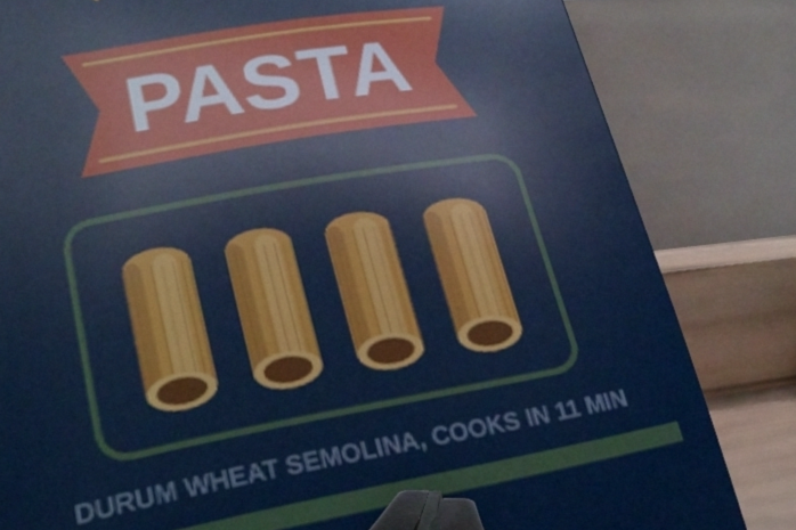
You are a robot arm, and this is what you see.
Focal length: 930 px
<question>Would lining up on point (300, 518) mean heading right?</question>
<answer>No.</answer>
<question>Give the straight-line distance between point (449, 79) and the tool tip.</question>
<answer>10.0 cm.</answer>
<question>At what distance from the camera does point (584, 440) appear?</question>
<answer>18.4 cm.</answer>
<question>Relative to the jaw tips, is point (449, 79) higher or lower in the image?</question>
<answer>Higher.</answer>
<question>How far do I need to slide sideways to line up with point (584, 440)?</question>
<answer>3.0 cm to the right.</answer>
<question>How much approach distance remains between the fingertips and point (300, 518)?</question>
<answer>1.2 cm.</answer>
